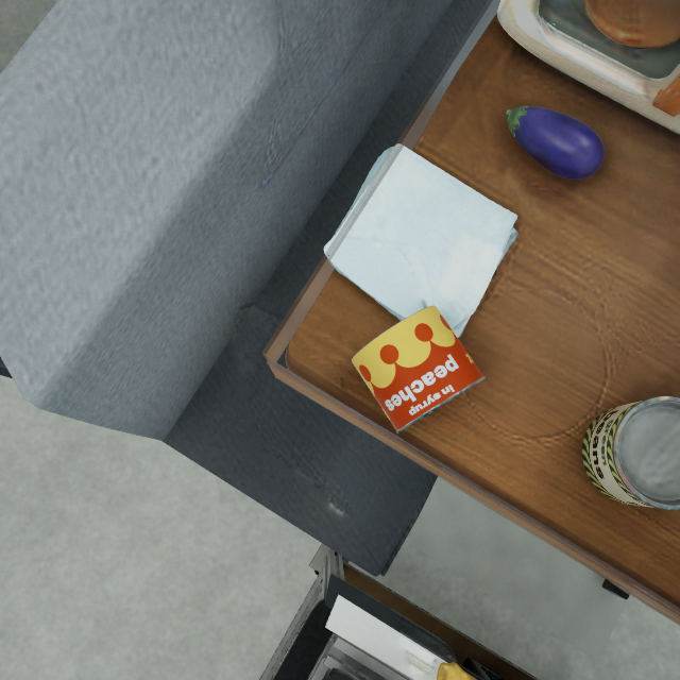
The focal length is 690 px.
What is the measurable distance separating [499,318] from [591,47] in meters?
0.207

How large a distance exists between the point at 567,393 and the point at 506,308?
0.072 meters

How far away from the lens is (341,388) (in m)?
0.478

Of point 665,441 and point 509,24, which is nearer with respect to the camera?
point 665,441

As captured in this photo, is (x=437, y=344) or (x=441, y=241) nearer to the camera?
(x=437, y=344)

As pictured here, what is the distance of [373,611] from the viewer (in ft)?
1.485

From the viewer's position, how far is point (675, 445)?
42.5cm

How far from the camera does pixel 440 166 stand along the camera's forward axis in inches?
20.06

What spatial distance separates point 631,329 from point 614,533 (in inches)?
5.54

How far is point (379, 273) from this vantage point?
486mm

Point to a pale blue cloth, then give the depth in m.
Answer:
(419, 230), 0.493 m

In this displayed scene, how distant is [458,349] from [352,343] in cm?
8.5

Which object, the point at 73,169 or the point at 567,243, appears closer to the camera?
the point at 73,169

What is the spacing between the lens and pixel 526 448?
0.472 m

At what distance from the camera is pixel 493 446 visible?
0.472 meters

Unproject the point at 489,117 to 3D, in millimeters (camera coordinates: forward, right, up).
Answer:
(517, 111, 166)

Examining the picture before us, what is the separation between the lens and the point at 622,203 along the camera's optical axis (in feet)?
1.661

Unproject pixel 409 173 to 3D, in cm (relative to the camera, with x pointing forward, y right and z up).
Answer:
(50.0, 5.0, 12.0)

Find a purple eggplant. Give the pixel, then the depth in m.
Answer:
[575, 153], 0.474 m
